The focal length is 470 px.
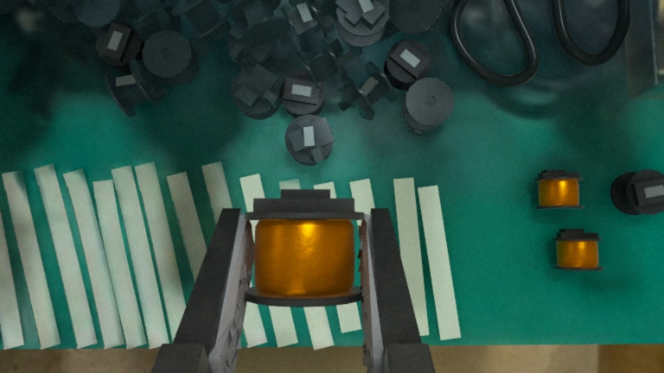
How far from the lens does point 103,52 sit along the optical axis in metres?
0.302

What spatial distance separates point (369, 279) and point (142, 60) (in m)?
0.271

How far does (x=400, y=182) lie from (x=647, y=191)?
0.152 meters

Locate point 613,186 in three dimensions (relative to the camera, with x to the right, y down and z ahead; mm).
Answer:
(187, 0, 316)

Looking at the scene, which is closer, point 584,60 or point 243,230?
point 243,230

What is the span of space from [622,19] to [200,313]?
34.4cm

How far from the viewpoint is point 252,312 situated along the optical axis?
310 mm

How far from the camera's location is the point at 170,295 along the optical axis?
1.020ft

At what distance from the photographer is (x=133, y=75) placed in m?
0.292

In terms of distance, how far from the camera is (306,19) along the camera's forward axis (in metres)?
0.295

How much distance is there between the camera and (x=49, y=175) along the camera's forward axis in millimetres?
316

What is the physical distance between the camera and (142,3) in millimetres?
304

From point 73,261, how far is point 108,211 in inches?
1.57

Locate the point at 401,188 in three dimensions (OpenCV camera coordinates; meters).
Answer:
(0.046, 0.001, 0.315)

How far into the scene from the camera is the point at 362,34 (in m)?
0.275

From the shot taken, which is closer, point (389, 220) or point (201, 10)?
point (389, 220)

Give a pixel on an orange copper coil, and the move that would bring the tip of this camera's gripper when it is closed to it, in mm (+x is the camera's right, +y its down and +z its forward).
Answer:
(311, 275), offset (2, 7, -20)
